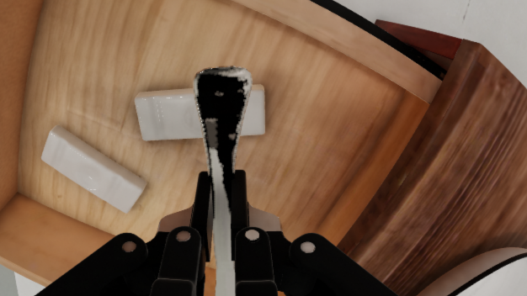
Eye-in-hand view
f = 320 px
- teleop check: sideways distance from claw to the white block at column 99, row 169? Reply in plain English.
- My estimate is 11.1 cm to the left.
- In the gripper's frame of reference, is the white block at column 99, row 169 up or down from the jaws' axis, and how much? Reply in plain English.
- Move the gripper 5.5 cm down.
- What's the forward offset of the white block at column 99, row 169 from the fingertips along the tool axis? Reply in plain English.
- Estimated 8.9 cm.
